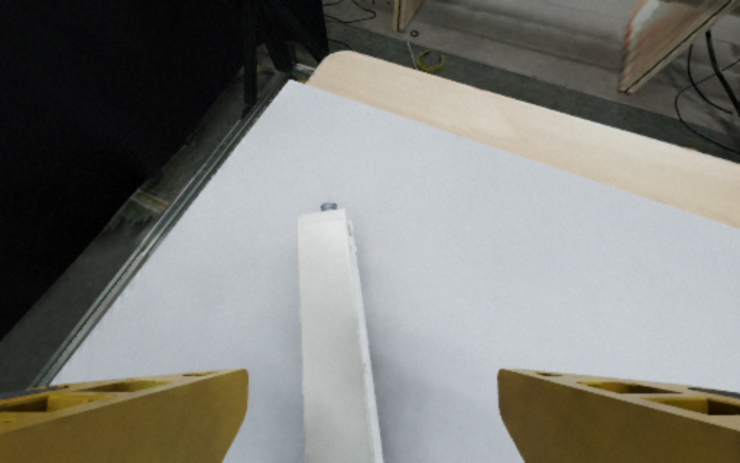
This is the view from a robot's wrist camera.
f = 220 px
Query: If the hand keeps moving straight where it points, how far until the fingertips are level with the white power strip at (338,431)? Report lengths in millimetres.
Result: 23 mm.
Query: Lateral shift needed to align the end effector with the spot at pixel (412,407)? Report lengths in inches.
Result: Right by 1.1 in.
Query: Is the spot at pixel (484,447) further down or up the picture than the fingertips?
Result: Down.
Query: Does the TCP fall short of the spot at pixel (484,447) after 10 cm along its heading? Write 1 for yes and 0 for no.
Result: 0
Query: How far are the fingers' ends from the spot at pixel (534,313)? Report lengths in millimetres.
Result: 159 mm.
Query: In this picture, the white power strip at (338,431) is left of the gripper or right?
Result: Left.
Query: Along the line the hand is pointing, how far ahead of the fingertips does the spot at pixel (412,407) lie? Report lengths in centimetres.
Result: 8.6 cm.
